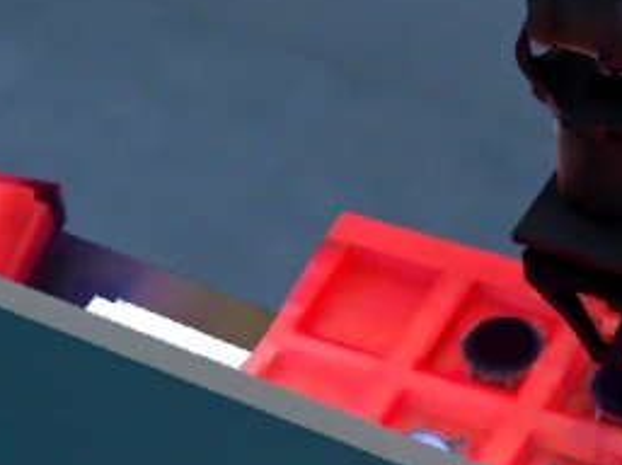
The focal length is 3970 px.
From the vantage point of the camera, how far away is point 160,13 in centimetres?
361.1

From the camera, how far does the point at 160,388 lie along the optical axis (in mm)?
1469

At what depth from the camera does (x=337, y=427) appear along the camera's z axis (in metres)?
1.449

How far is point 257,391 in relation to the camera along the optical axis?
146.6cm

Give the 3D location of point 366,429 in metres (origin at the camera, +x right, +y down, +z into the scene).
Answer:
(0.020, 0.072, 1.447)

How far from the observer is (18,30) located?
142.26 inches

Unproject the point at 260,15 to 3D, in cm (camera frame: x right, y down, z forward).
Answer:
(-4.6, -19.6, 359.9)

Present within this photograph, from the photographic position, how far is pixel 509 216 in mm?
3375

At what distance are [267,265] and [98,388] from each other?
1890 millimetres

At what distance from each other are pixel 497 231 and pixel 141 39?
42.0 centimetres

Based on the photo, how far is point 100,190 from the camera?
11.315 ft

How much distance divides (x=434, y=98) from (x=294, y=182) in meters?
0.158

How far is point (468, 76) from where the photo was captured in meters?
3.512

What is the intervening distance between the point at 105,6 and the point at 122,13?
0.065ft

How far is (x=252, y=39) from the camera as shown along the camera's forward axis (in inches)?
140.65

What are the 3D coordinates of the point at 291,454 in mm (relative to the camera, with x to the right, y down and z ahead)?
(-7, 80, 1439)
